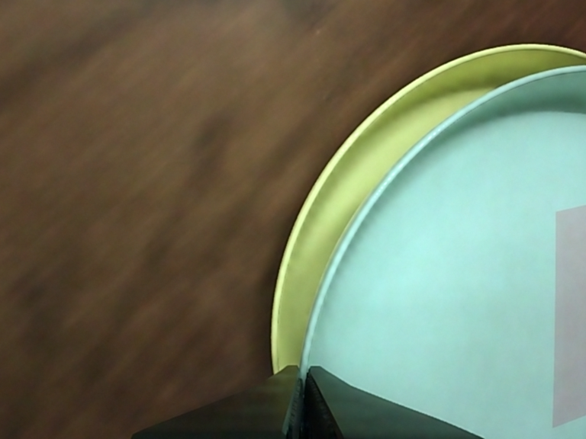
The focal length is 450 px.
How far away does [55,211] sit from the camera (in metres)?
0.138

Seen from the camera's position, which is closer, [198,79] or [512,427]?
[198,79]

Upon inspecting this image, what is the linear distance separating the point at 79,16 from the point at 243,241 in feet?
0.273

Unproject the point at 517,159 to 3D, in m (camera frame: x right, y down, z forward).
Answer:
(0.075, -0.020, 0.152)

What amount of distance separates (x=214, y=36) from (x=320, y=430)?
11.6 cm

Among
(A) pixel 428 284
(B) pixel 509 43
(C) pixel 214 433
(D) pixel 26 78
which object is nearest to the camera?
(C) pixel 214 433

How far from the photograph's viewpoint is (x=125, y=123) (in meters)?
0.138

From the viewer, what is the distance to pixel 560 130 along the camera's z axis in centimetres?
15.5

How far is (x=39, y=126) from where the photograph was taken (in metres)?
0.132

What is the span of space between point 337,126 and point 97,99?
7.8cm

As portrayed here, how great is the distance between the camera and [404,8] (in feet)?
0.518

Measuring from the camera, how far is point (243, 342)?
0.166m

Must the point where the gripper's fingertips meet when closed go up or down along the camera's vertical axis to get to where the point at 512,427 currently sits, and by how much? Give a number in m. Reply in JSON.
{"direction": "down", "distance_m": 0.031}

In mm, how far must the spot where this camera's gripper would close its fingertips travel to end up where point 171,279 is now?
56

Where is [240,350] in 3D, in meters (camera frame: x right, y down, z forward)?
(-0.019, 0.048, 0.167)

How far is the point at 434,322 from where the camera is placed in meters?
0.154

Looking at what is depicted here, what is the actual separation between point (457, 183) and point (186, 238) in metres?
0.090

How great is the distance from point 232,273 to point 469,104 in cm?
9.3

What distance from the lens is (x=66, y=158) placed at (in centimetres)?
13.6

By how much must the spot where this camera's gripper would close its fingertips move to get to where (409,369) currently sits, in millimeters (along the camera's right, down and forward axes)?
(37, 2, 21)

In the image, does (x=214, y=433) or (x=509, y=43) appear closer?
(x=214, y=433)

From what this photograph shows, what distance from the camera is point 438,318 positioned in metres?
0.154

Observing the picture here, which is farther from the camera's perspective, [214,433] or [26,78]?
[26,78]

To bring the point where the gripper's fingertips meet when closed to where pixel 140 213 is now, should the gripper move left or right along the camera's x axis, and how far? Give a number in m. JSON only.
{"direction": "left", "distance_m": 0.052}

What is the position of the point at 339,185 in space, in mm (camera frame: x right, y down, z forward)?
(16, -12, 158)

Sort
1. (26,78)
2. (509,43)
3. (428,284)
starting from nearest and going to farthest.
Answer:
(26,78)
(428,284)
(509,43)

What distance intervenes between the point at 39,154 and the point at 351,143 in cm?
9.2
